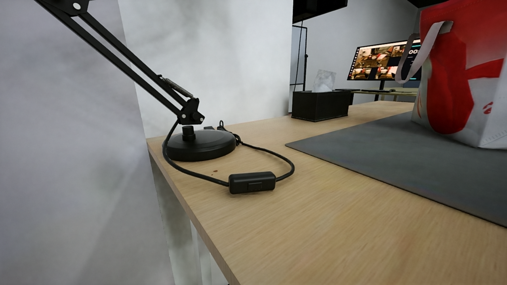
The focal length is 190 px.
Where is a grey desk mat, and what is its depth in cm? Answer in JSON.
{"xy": [369, 151], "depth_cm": 35.2}
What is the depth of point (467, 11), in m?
0.36
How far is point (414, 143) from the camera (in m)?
0.39
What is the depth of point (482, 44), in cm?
34.1
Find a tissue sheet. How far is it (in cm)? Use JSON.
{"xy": [323, 80], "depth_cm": 69.3}
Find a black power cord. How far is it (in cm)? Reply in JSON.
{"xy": [238, 181], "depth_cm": 21.1}
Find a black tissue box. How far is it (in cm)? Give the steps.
Pixel: (310, 101)
Opposite edges: (320, 92), (321, 121)
Size in the image = √((321 - 320)² + (121 - 92)²) = 29 px
Physical size ≈ 9.7 cm
Distance = focal length × physical size / size in the image = 190 × 9.7 / 29 = 63.6 cm
